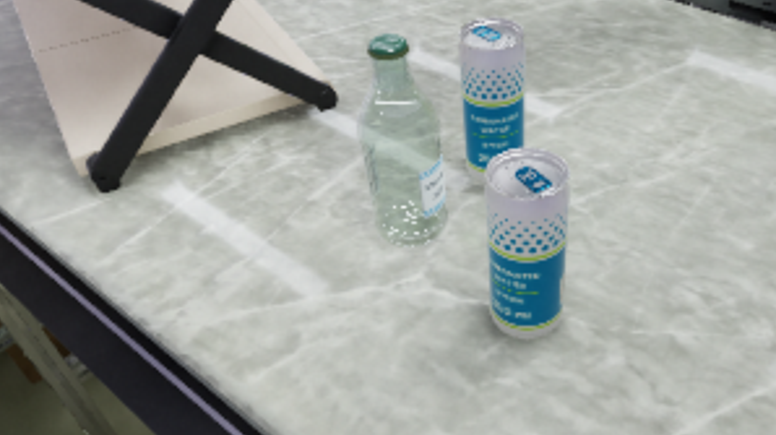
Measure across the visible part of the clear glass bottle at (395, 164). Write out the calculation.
True span ≈ 5.8 cm
Edges: (364, 168), (442, 160)
Apparent span = √((442 − 364)² + (168 − 160)²) = 78 px
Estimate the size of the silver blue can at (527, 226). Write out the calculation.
True span ≈ 13.5 cm
Edges: (527, 148), (527, 338)
Apparent span = 338 − 148 = 190 px
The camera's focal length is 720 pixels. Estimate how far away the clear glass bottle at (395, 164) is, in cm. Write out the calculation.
Depth = focal length × true span ÷ apparent span = 720 × 5.8 ÷ 78 = 53.5 cm
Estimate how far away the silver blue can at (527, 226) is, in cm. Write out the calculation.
Depth = focal length × true span ÷ apparent span = 720 × 13.5 ÷ 190 = 51.2 cm
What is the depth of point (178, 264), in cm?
58.8
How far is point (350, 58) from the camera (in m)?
0.820
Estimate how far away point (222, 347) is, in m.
0.525
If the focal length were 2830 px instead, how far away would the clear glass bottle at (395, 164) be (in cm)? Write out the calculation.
Depth = focal length × true span ÷ apparent span = 2830 × 5.8 ÷ 78 = 210.4 cm
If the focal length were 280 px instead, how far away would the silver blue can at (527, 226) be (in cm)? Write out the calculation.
Depth = focal length × true span ÷ apparent span = 280 × 13.5 ÷ 190 = 19.9 cm
